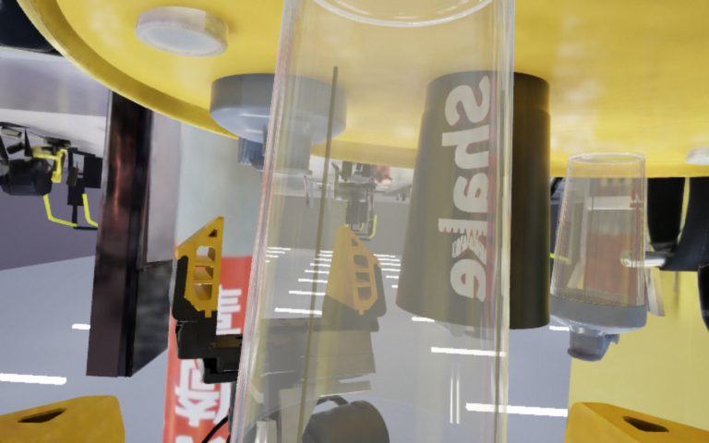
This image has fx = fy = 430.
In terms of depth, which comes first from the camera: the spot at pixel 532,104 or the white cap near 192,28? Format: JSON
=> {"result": "white cap near 192,28"}
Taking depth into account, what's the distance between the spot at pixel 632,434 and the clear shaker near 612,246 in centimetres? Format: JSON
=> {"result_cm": 39.5}
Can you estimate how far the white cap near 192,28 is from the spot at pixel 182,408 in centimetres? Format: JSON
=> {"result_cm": 46.8}
